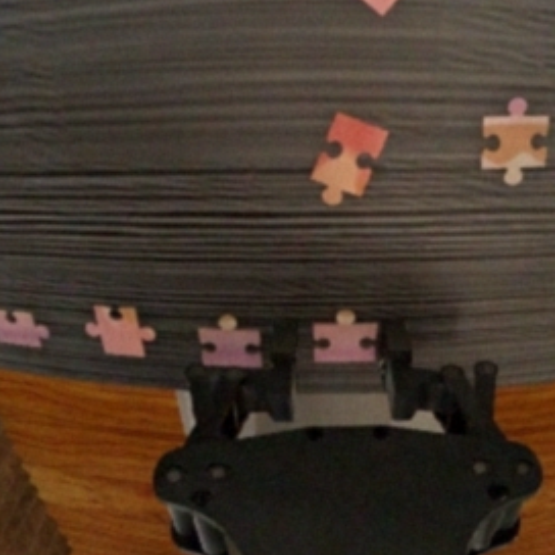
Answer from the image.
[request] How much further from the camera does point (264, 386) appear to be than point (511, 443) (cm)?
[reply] 3.7
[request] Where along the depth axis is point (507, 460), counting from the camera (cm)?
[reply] 11.1
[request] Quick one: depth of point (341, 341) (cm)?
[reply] 17.5
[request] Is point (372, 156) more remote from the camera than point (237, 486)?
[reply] Yep
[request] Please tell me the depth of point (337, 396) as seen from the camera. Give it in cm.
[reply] 58.6
